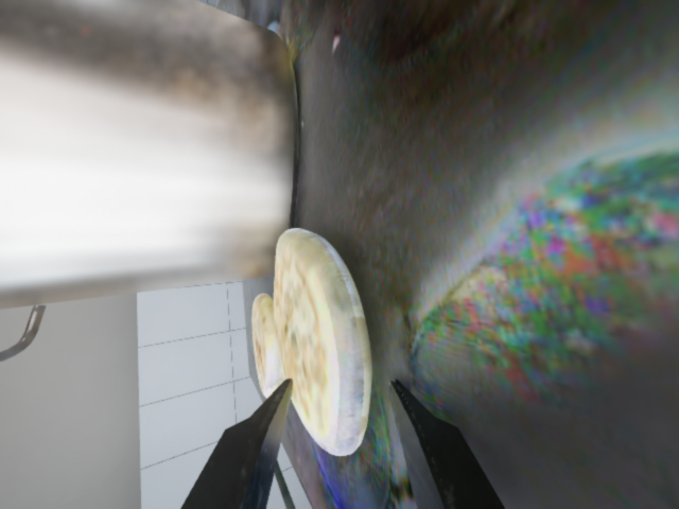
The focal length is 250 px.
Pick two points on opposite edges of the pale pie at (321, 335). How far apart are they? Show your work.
Physical span ≈ 11.1 cm
Edge pixels: (304, 229), (342, 455)
Span in pixels = √((342 - 304)² + (455 - 229)²) = 229 px
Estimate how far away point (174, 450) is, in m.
1.298
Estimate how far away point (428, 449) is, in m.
0.064
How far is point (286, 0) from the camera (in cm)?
20.2
